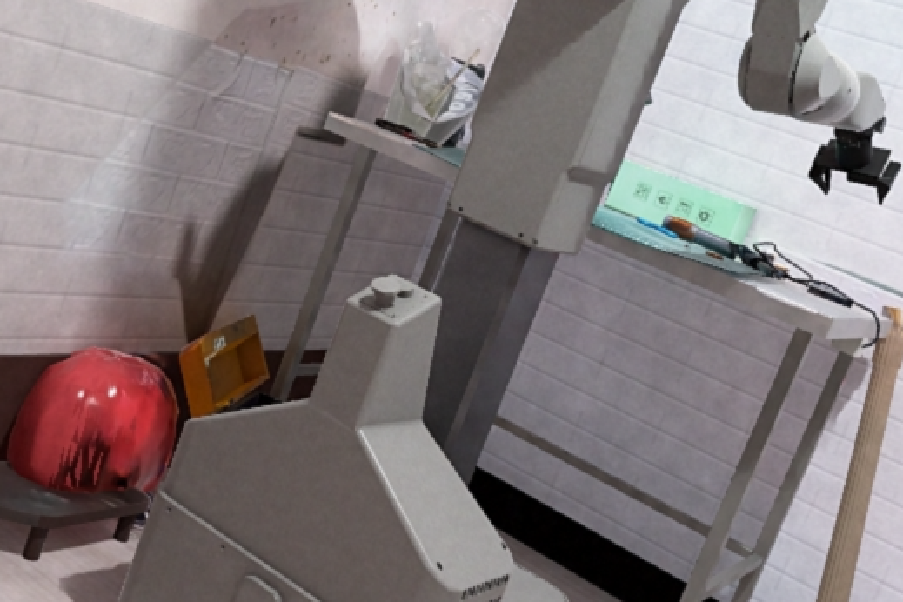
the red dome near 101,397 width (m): 0.28
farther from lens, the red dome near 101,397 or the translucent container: translucent container
